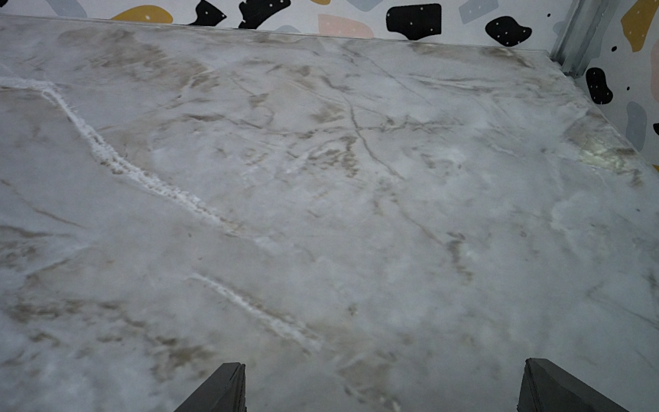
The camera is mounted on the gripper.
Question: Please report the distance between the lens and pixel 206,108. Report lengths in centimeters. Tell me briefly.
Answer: 33.5 cm.

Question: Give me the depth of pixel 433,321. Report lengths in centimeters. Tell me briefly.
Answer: I'd say 22.4 cm.

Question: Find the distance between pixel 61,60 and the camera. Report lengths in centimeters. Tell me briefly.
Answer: About 36.1 cm.

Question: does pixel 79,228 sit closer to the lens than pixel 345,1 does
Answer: Yes

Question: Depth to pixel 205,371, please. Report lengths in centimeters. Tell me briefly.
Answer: Pixel 205,371 sits about 19.5 cm away.

